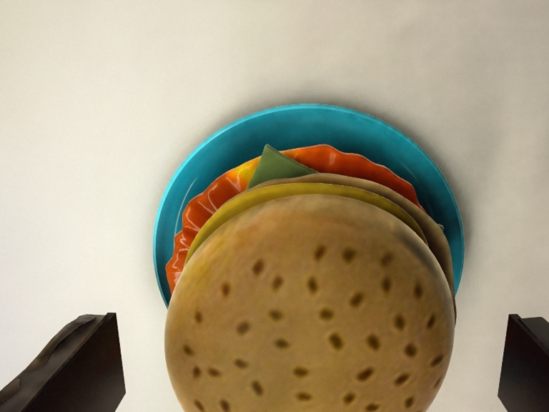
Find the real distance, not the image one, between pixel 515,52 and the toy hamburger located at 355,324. 10.2 centimetres.
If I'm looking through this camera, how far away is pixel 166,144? 14.0 centimetres.
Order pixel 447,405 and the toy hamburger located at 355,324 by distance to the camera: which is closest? The toy hamburger located at 355,324.
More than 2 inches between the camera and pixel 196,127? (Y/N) Y.
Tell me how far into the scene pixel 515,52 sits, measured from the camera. 12.7 centimetres.
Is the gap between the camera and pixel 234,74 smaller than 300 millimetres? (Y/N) Y.
